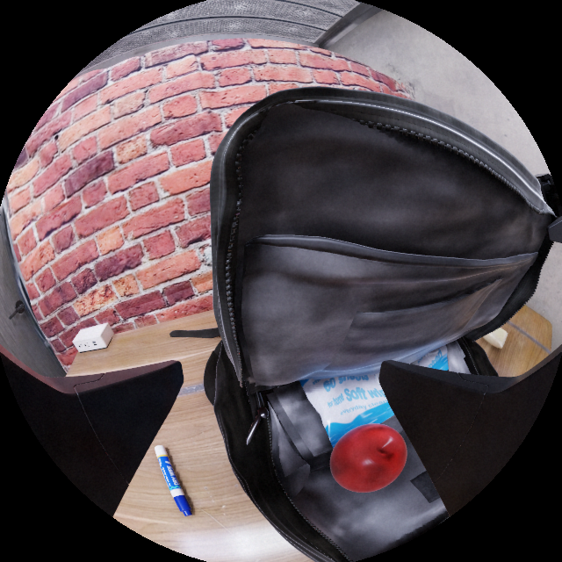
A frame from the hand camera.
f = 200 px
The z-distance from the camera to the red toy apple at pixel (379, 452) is 0.116 m.
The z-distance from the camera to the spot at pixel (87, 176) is 0.288 m.
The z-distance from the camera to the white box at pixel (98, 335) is 0.385 m.
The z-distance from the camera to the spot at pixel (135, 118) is 0.291 m.
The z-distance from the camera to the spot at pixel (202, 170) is 0.419 m.
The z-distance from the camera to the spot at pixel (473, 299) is 0.104 m.
